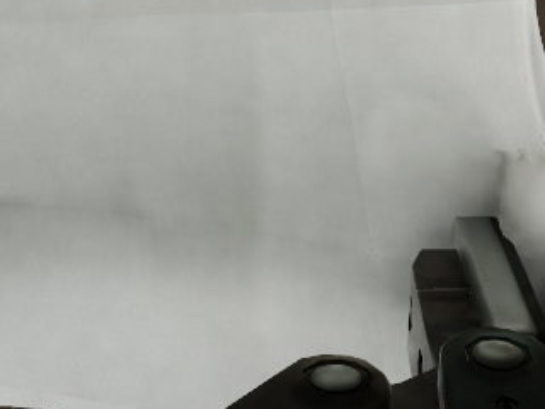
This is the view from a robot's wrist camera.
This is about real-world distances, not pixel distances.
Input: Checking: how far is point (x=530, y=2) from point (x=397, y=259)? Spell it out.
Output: Forty-four millimetres
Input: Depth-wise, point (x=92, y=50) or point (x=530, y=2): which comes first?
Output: Point (x=530, y=2)
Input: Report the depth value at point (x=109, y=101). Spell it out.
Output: One hundred ninety-three millimetres
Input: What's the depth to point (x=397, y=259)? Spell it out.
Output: One hundred seventy-five millimetres
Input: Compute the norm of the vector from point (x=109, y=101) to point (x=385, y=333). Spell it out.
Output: Sixty-two millimetres
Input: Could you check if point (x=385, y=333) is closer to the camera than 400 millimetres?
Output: Yes
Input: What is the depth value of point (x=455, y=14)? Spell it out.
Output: One hundred fifty-nine millimetres
